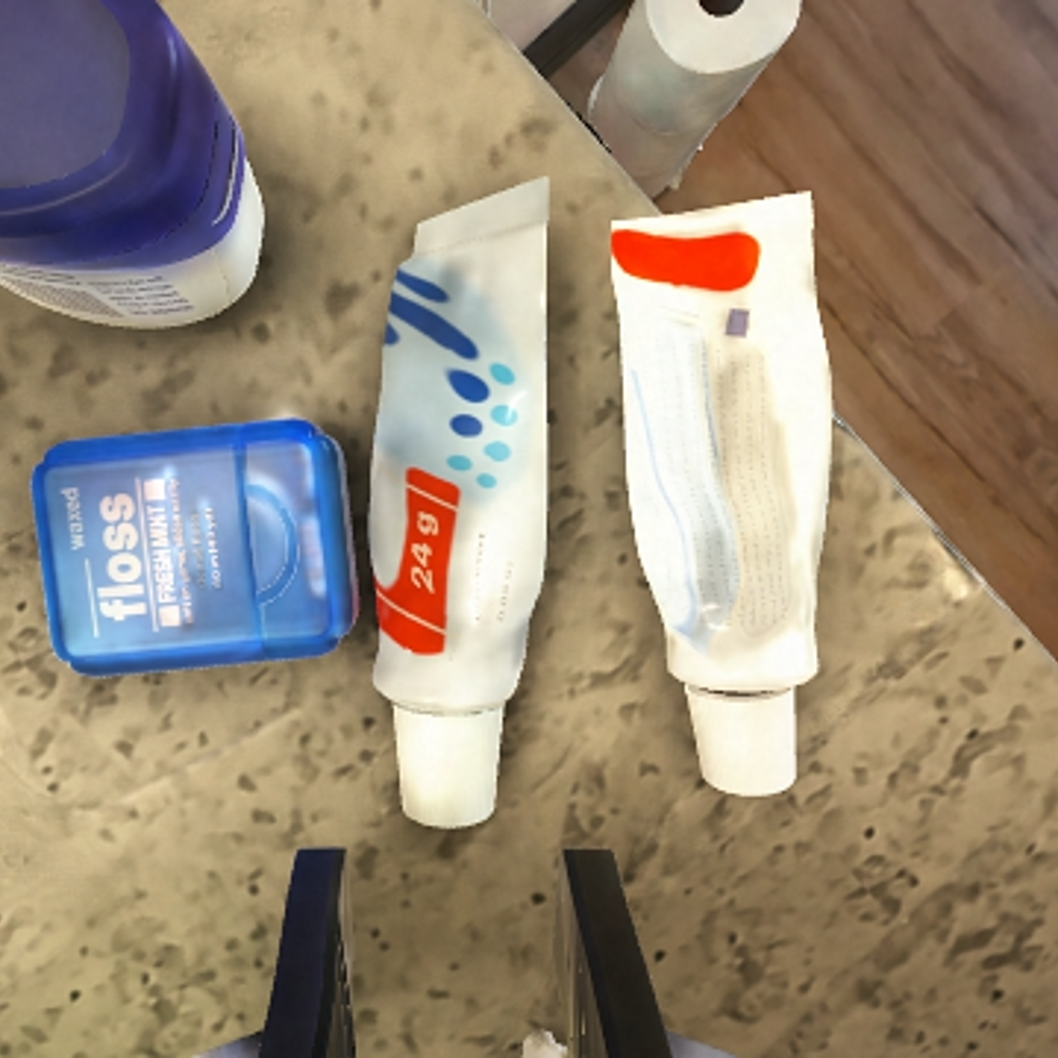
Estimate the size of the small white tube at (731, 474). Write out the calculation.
Actual span ≈ 8.4 cm
Edges: (712, 208), (748, 696)
Span in pixels = √((748 − 712)² + (696 − 208)²) = 489 px
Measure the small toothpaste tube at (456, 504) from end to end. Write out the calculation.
Actual span ≈ 8.2 cm
Edges: (455, 713), (459, 208)
Span in pixels = √((459 − 455)² + (713 − 208)²) = 505 px
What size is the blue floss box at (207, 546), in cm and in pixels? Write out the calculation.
Actual span ≈ 5.2 cm
Edges: (41, 563), (351, 532)
Span in pixels = √((351 − 41)² + (563 − 532)²) = 312 px
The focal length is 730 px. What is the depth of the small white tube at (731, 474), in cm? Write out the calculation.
Distance = focal length × actual span / span in pixels = 730 × 8.4 / 489 = 12.5 cm
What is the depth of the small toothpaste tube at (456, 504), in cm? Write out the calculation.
Distance = focal length × actual span / span in pixels = 730 × 8.2 / 505 = 11.9 cm
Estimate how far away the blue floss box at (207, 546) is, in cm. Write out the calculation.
Distance = focal length × actual span / span in pixels = 730 × 5.2 / 312 = 12.2 cm
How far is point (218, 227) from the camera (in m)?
0.098
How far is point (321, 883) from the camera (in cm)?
9.6
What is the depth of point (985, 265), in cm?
96.6
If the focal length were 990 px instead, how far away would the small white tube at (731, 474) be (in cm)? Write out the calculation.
Distance = focal length × actual span / span in pixels = 990 × 8.4 / 489 = 17.0 cm
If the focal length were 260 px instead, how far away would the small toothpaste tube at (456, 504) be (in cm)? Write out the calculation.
Distance = focal length × actual span / span in pixels = 260 × 8.2 / 505 = 4.2 cm
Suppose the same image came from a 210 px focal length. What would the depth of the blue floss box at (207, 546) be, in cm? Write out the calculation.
Distance = focal length × actual span / span in pixels = 210 × 5.2 / 312 = 3.5 cm
